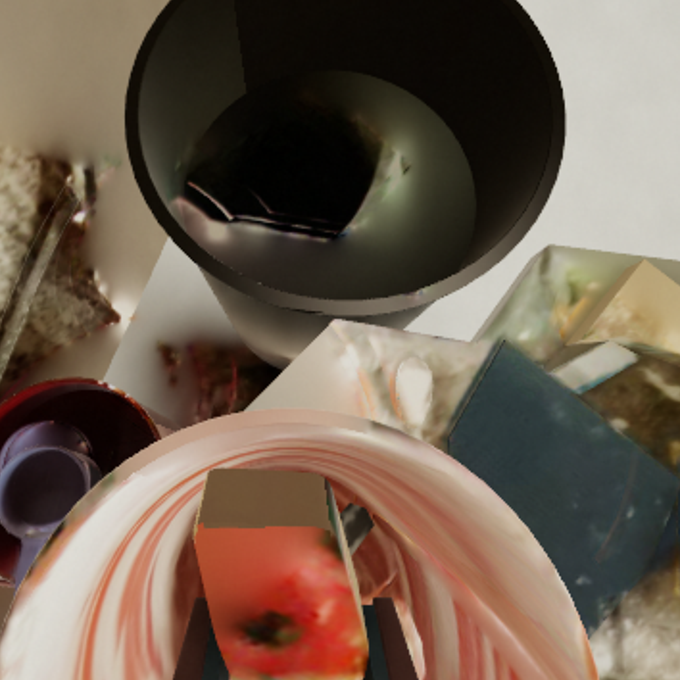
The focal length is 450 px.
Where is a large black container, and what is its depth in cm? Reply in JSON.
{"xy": [279, 131], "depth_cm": 72.7}
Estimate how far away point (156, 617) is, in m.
0.30
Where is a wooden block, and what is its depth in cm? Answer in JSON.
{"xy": [623, 314], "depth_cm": 35.2}
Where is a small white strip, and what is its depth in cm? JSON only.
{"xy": [567, 373], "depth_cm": 35.4}
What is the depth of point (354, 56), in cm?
71.6
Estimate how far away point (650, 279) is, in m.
0.36
